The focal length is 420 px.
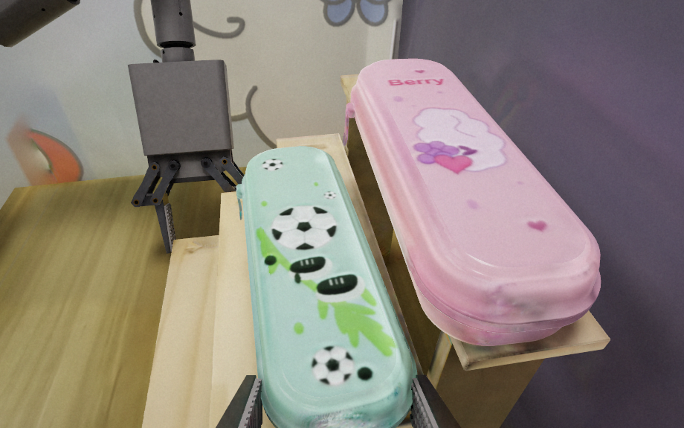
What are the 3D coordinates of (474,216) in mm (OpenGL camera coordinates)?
(54, -1, -173)

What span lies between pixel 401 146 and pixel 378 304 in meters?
0.082

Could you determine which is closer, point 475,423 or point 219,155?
point 475,423

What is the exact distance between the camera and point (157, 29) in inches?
16.76

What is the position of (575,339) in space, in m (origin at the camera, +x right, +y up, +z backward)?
(0.099, -0.054, -0.180)

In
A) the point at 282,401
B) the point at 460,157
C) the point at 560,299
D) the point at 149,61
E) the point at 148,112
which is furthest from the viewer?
the point at 149,61

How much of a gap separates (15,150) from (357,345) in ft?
2.247

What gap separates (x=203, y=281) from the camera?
1.407 feet

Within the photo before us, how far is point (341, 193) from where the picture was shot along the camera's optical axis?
0.281 meters

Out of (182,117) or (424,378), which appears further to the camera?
(182,117)

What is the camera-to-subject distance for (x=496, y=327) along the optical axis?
0.158 metres

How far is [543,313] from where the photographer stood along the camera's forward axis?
0.515ft

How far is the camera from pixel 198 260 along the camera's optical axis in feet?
1.478

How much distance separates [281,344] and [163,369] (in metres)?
0.218

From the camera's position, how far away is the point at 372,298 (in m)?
0.214

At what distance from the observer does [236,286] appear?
349 mm

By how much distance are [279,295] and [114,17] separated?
1.751 ft
